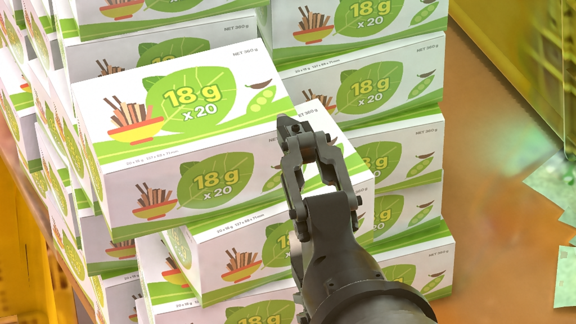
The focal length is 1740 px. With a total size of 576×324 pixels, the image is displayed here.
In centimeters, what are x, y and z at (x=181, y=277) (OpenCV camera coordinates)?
(-7.8, 8.5, 127.2)

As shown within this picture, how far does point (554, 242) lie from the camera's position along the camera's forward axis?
61.88 inches

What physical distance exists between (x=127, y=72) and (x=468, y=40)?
0.62 meters

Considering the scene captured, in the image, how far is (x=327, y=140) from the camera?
1.03 metres

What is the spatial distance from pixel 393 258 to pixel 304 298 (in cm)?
47.7

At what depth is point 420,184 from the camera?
4.674ft

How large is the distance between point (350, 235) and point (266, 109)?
20.3 cm

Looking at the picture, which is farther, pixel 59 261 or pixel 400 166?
pixel 59 261

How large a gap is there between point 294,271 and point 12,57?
1.729 feet

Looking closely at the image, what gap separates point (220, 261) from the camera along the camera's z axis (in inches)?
48.12

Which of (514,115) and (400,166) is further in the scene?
(514,115)

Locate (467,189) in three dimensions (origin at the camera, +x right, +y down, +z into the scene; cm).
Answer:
(16.7, 2.6, 161.8)

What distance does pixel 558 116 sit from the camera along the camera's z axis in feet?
5.32

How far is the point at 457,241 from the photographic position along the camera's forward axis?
157.5cm

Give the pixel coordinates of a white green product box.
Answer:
(149, 123)

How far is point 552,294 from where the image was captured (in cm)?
153.0

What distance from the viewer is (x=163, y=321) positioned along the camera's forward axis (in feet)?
4.12

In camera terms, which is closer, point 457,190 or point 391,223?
point 391,223
